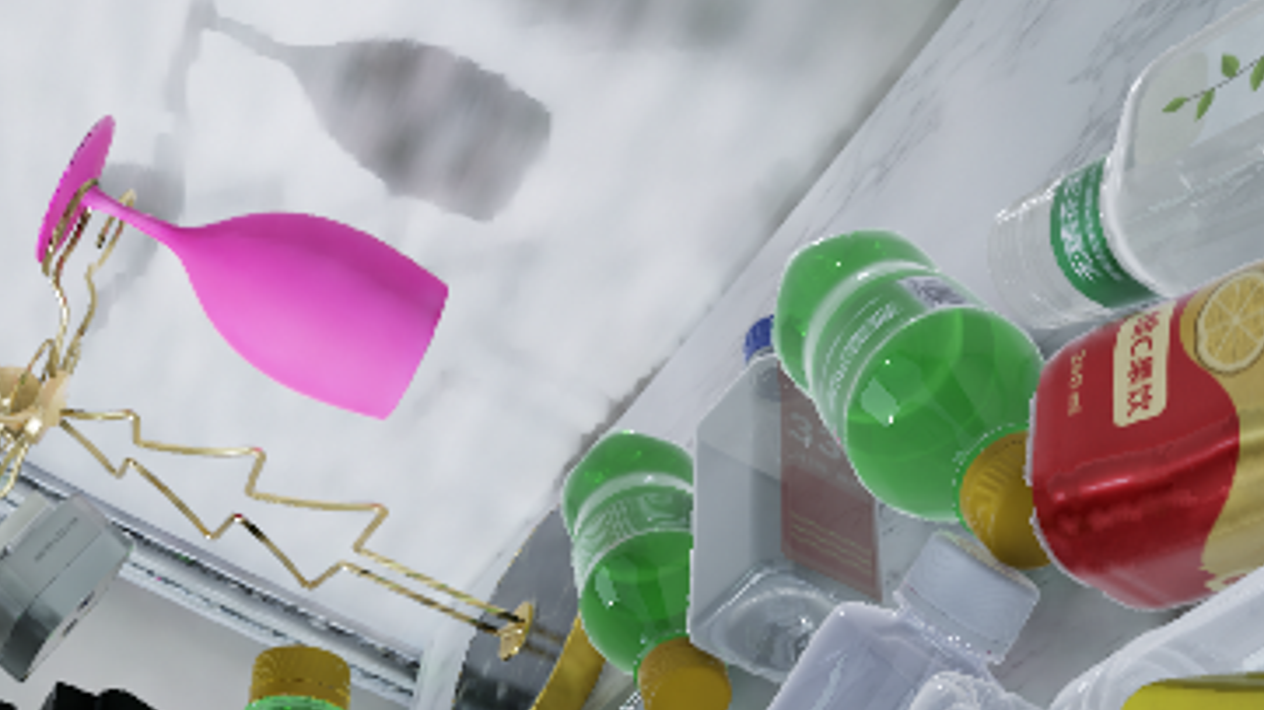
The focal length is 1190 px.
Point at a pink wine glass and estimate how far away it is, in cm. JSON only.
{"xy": [295, 295], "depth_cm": 48.4}
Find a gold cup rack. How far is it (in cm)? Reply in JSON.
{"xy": [526, 662], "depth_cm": 56.5}
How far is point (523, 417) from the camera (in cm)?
71.6
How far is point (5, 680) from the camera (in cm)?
74.5
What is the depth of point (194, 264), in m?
0.50
